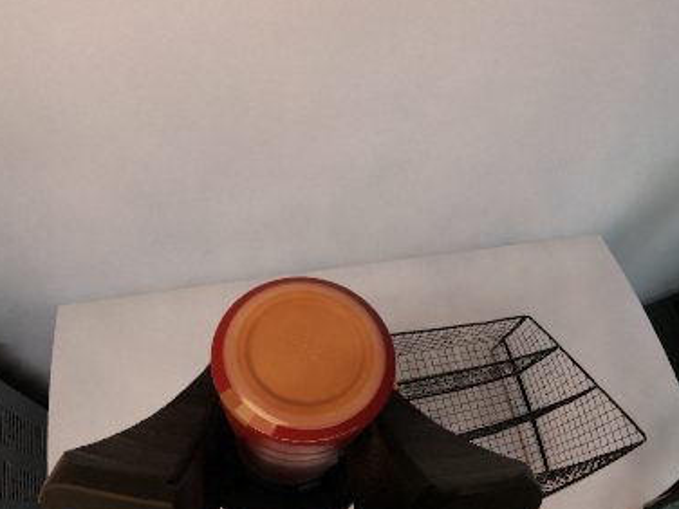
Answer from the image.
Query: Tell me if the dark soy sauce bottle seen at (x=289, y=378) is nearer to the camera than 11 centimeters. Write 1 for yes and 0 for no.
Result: 1
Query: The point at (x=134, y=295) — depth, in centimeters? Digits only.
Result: 59.1
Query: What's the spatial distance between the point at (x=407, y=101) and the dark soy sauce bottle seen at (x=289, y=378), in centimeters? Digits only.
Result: 43.4
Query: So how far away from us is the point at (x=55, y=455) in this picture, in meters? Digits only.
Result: 0.411
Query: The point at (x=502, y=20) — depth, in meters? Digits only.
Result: 0.366
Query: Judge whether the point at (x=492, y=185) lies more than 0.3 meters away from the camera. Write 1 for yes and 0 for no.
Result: 1
